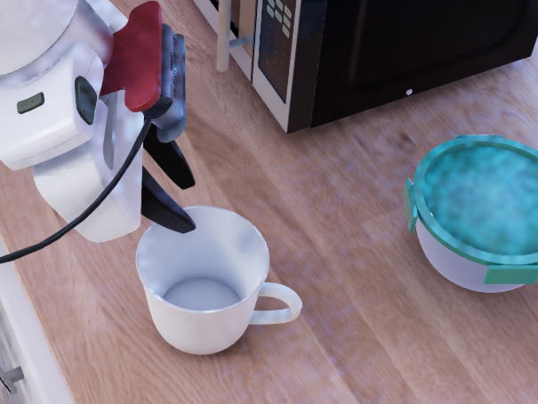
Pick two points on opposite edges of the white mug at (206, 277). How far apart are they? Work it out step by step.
Physical size ≈ 10.4 cm
Edge pixels: (147, 302), (268, 251)
Size in pixels = √((268 - 147)² + (302 - 251)²) = 131 px
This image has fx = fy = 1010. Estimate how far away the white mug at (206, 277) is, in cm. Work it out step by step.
Distance = focal length · physical size / size in pixels = 1010 · 10.4 / 131 = 80.2 cm
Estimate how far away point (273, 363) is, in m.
0.83
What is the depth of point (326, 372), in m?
0.83
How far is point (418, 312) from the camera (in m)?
0.87
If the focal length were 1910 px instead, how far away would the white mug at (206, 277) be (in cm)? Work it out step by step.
Distance = focal length · physical size / size in pixels = 1910 · 10.4 / 131 = 151.6 cm
